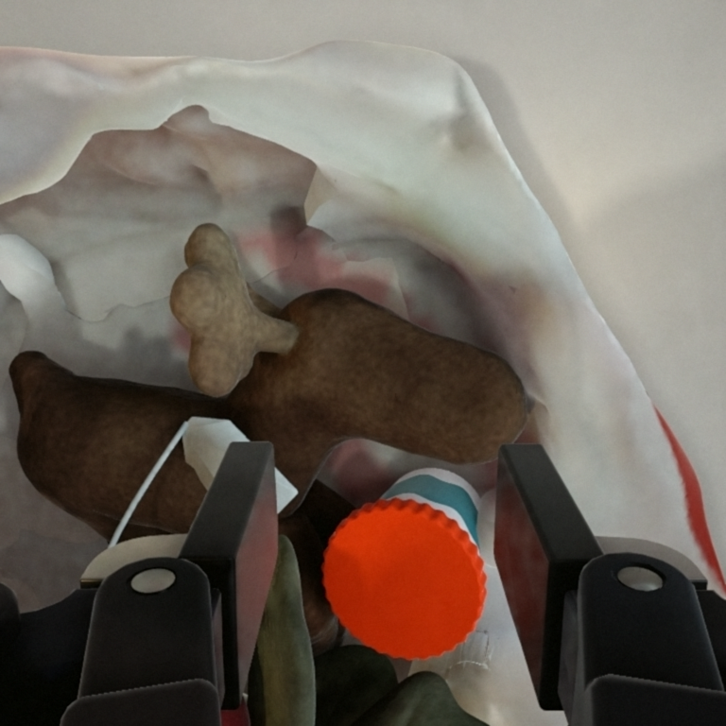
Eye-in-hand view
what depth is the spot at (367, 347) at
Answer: about 234 mm
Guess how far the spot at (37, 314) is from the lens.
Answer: about 317 mm
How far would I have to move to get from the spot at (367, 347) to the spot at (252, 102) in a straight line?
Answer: about 79 mm
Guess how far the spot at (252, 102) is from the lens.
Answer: about 198 mm
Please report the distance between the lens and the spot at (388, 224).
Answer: about 239 mm
